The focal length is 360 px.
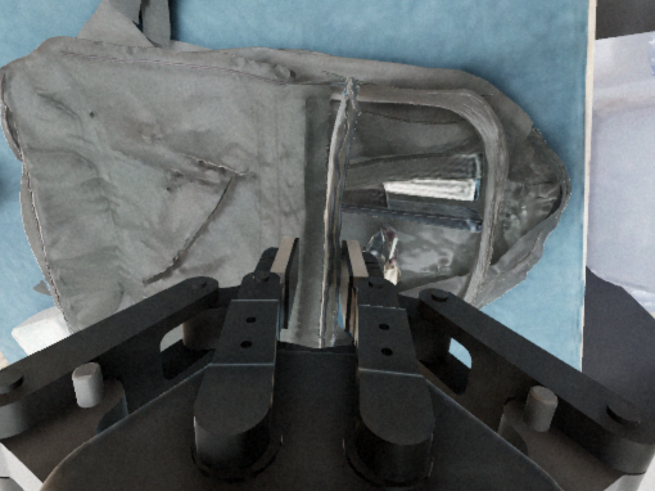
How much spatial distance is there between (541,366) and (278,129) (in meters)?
0.222

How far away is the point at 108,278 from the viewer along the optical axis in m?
0.349

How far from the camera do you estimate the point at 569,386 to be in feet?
0.260

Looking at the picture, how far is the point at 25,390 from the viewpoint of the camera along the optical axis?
0.225 feet

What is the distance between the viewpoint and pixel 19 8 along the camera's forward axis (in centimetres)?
30.1

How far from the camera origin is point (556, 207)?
0.949ft

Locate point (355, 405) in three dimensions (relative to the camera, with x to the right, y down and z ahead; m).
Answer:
(0.005, 0.031, 0.072)

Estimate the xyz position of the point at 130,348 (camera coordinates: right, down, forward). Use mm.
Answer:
(-46, 24, 85)

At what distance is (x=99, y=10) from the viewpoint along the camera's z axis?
0.279 m

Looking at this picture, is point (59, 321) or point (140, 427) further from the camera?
point (59, 321)

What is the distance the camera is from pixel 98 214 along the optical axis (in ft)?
1.069

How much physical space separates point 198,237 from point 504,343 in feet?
0.913

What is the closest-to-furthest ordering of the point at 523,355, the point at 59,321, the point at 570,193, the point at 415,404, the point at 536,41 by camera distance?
the point at 415,404 < the point at 523,355 < the point at 536,41 < the point at 570,193 < the point at 59,321

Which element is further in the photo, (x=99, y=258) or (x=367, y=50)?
(x=99, y=258)

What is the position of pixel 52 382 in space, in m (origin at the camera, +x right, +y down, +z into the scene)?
(-0.054, 0.026, 0.071)

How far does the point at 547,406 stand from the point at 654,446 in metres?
0.016

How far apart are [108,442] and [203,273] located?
0.898ft

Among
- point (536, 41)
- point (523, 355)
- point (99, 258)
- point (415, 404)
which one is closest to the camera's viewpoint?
point (415, 404)

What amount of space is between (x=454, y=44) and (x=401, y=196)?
0.384 feet

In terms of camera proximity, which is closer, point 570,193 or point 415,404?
point 415,404

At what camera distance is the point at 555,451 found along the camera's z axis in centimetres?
7.3

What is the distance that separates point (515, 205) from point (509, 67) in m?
0.100

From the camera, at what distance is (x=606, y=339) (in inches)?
19.22
